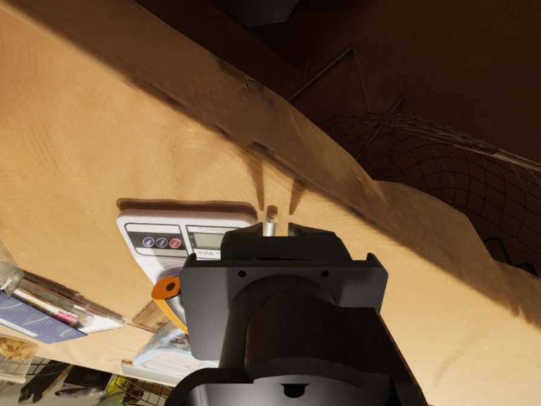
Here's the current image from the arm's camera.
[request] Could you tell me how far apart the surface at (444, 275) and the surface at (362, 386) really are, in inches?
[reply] 10.2
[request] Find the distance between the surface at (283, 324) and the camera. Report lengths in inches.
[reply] 3.2
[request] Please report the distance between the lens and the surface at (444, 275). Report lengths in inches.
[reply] 10.5
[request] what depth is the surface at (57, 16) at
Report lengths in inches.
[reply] 5.8
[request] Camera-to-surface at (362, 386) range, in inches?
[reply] 2.8
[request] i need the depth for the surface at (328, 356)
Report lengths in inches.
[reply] 2.8
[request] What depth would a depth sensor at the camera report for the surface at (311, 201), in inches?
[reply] 8.3
